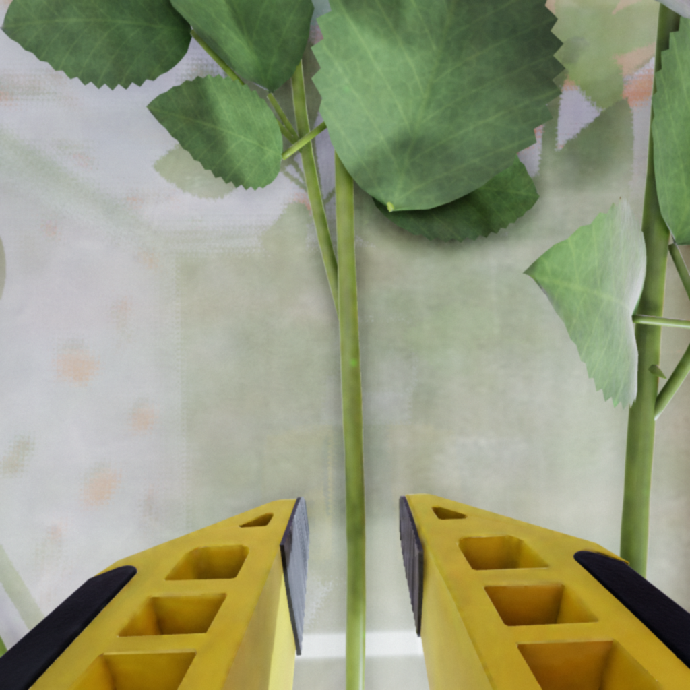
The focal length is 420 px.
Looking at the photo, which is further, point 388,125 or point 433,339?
point 433,339

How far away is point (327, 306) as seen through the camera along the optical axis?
0.387 ft

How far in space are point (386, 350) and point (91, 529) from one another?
0.097 meters

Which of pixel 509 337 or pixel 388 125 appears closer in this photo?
pixel 388 125

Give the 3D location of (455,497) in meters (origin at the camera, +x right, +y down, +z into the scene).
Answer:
(0.030, 0.042, 0.115)

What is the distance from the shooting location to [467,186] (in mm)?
93

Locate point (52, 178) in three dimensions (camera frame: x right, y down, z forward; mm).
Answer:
(-85, -48, 122)

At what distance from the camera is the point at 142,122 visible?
0.399ft

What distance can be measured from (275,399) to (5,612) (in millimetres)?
97

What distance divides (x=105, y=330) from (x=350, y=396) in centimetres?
7.6

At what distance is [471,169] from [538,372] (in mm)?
58

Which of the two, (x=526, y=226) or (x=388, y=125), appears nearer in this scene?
(x=388, y=125)

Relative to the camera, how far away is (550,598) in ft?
0.183

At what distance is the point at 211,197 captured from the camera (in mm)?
120

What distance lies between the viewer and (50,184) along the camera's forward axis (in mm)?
122

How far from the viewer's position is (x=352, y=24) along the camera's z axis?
8.3 centimetres

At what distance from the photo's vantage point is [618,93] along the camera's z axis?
0.117 metres
